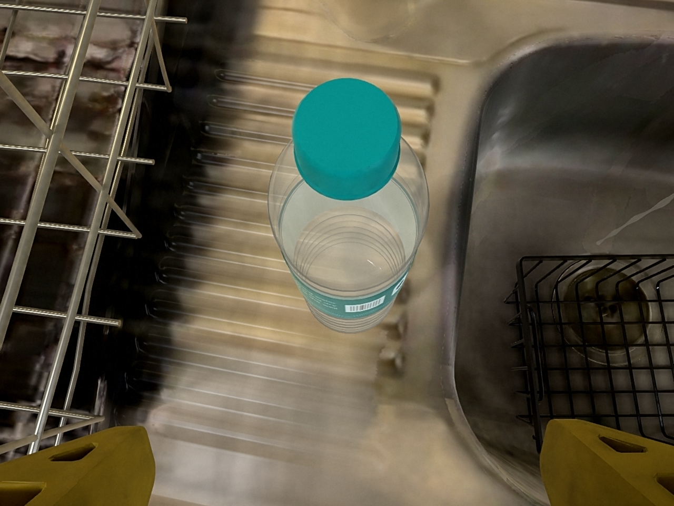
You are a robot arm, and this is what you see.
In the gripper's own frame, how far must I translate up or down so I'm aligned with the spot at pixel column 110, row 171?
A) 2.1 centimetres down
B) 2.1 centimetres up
B) 2.1 centimetres up
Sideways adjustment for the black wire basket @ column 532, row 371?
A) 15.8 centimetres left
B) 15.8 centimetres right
B) 15.8 centimetres right
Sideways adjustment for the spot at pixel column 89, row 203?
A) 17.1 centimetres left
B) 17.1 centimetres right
A) 17.1 centimetres left
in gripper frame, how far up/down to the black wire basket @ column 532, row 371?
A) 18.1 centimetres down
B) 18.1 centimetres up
A) 18.1 centimetres down
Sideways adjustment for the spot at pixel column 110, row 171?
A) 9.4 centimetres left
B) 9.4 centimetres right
A) 9.4 centimetres left
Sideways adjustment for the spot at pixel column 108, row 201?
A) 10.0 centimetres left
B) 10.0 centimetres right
A) 10.0 centimetres left
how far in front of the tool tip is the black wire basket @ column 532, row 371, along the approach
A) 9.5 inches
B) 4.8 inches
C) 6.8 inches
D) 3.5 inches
A) 9.5 inches
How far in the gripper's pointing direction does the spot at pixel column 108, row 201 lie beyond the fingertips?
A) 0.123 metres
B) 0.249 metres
A) 0.123 metres
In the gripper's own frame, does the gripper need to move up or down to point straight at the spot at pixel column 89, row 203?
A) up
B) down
B) down
